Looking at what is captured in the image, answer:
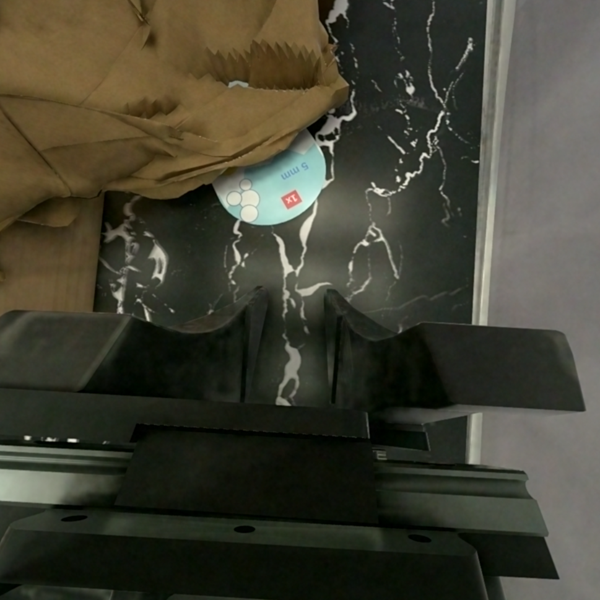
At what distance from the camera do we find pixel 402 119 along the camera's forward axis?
16.4 cm

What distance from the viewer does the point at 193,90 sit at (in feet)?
0.440

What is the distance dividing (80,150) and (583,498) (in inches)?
10.74

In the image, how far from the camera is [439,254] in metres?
0.156

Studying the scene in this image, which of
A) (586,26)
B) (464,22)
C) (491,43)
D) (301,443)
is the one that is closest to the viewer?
(301,443)

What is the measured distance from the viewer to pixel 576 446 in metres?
0.105

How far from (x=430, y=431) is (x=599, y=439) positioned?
0.072m

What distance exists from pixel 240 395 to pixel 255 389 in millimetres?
43

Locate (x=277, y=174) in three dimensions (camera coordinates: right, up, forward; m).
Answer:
(-0.016, 0.090, 0.162)

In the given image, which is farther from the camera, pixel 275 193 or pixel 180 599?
pixel 275 193

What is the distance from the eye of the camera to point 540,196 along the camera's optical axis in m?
0.136

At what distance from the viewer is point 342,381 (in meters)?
0.098

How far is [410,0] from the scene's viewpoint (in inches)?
6.71

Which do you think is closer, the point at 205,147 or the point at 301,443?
the point at 301,443

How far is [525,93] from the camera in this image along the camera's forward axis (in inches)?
6.16

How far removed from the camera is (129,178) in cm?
12.3

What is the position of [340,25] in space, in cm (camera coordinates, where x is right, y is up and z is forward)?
(3.1, 21.0, 17.1)

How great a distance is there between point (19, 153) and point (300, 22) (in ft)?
0.503

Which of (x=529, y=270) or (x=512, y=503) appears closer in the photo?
(x=512, y=503)

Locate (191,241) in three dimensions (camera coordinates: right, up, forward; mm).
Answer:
(-77, 42, 162)

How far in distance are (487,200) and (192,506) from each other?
0.777 feet

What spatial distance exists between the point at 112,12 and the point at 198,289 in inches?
5.70

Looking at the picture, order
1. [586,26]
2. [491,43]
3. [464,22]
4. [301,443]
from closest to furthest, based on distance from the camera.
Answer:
[301,443]
[586,26]
[464,22]
[491,43]
